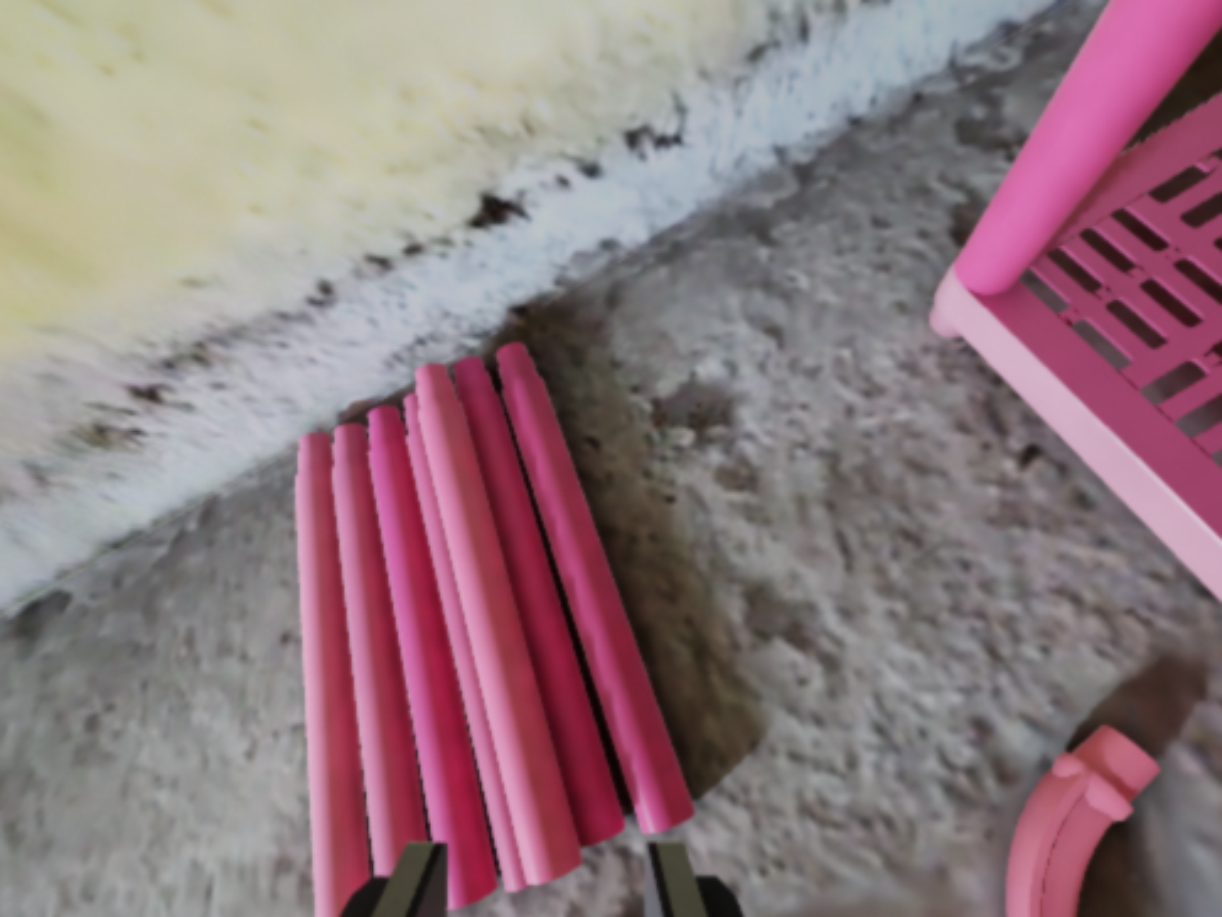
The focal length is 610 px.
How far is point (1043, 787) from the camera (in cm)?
23.8
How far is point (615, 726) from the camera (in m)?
0.273
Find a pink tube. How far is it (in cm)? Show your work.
Position in the image: (606, 625)
Opposite edges: (509, 344), (670, 828)
Span in the image = √((670 − 509)² + (828 − 344)²) = 510 px
Real span ≈ 24.2 cm
Distance = focal length × real span / span in the image = 610 × 24.2 / 510 = 28.9 cm
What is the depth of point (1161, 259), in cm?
25.2
